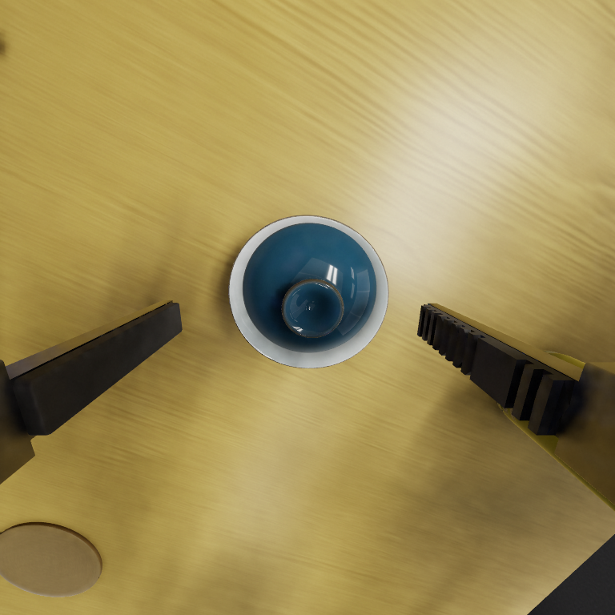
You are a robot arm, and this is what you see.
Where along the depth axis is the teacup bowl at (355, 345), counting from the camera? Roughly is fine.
14 cm.
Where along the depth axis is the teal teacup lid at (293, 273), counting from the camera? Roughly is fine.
12 cm.
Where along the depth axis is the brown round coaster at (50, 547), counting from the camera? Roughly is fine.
24 cm.
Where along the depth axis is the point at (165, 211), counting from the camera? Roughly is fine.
16 cm.
